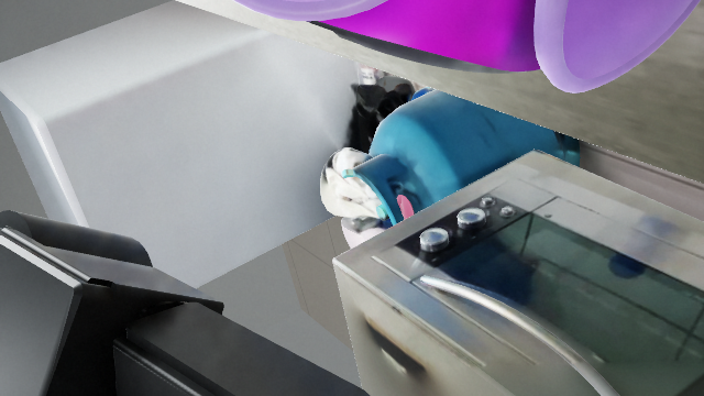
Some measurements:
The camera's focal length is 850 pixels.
[request] I'd like the distance from the camera to the spot at [482, 67]. Report lengths in millimetres. Digits only.
[reply] 151
[request] I'd like the distance from the camera to the spot at [461, 121]. Report lengths in millimetres. Digits only.
[reply] 1753
[request] I'd like the distance from the camera to the spot at [150, 303]. Report lengths in millimetres. Digits only.
[reply] 443
